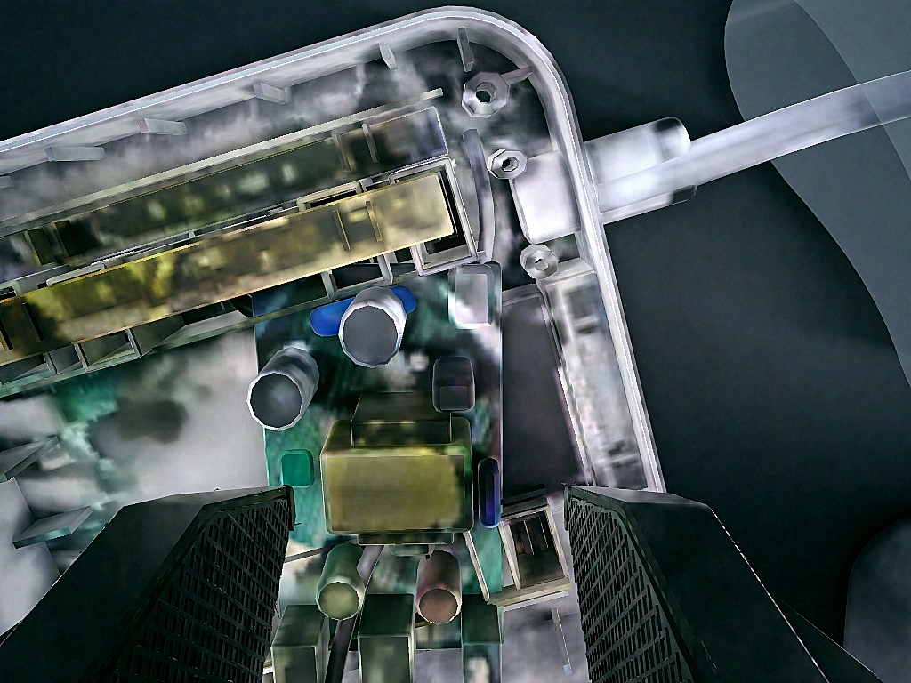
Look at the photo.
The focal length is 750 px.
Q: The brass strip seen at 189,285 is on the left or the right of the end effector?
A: left
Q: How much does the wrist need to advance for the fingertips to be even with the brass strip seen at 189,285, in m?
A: 0.012
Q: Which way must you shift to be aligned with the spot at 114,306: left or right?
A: left
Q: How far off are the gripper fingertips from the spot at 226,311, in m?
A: 0.047
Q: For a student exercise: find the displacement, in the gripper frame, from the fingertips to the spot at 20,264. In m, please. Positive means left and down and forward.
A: (0.061, -0.025, 0.028)
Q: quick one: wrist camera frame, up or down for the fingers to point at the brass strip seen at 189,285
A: up
